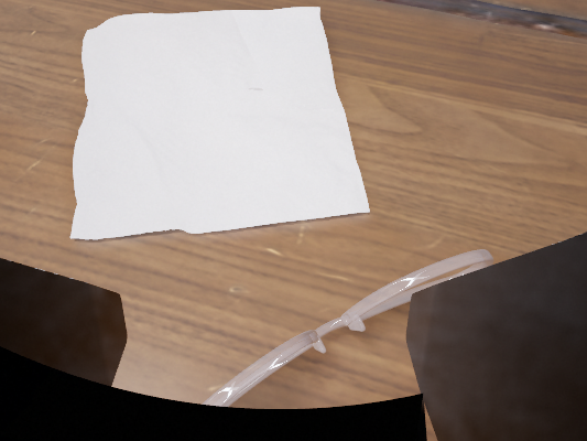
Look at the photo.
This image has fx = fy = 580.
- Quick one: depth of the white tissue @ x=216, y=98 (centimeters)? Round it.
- 31 cm from the camera.
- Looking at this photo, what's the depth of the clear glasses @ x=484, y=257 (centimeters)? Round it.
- The clear glasses @ x=484, y=257 sits about 21 cm away.
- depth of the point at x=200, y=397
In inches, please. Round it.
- About 9 in from the camera.
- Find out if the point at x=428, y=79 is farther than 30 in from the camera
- Nope
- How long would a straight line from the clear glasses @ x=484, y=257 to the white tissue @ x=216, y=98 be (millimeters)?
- I'd say 169 mm.
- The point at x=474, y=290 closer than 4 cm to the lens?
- Nope
